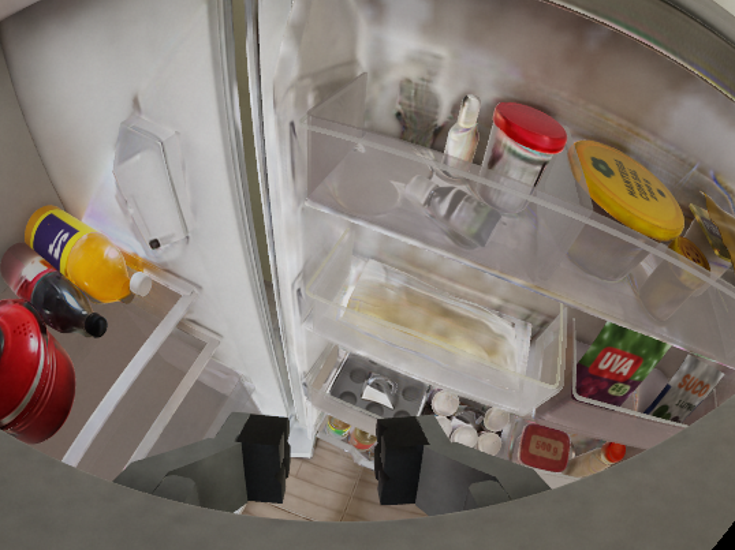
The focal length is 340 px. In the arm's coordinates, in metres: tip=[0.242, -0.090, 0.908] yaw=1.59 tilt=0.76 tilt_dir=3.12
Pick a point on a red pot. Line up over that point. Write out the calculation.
Red pot: at (56, 378)
Going straight down, the gripper lands at: (316, 504)
Offset right in the picture ≈ -0.316 m
Offset up in the picture ≈ 0.062 m
Picture right, in the arm's axes = (cos(yaw), sin(yaw)) = (cos(1.59), sin(1.59)) = (-0.019, 1.000)
Picture up, in the arm's axes = (-sin(yaw), cos(yaw)) = (-1.000, -0.019)
Move = offset right × picture right + offset up × picture up = -0.316 × (-0.019, 1.000) + 0.062 × (-1.000, -0.019) = (-0.056, -0.317) m
Goal = tip + move = (0.242, -0.090) + (-0.056, -0.317) = (0.186, -0.407) m
Distance to move = √((-0.056)² + (-0.317)²) = 0.322 m
Lined up before moving (within 0.02 m)? 0.322 ≥ 0.02, so no
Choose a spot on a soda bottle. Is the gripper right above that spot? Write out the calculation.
Soda bottle: at (68, 300)
Going straight down, the gripper lands at: (316, 504)
Offset right in the picture ≈ -0.342 m
Offset up in the picture ≈ 0.168 m
Picture right, in the arm's axes = (cos(yaw), sin(yaw)) = (cos(1.59), sin(1.59)) = (-0.019, 1.000)
Picture up, in the arm's axes = (-sin(yaw), cos(yaw)) = (-1.000, -0.019)
Move = offset right × picture right + offset up × picture up = -0.342 × (-0.019, 1.000) + 0.168 × (-1.000, -0.019) = (-0.162, -0.345) m
Goal = tip + move = (0.242, -0.090) + (-0.162, -0.345) = (0.080, -0.435) m
Distance to move = √((-0.162)² + (-0.345)²) = 0.381 m
Lined up (within 0.02 m)? 0.381 ≥ 0.02, so no
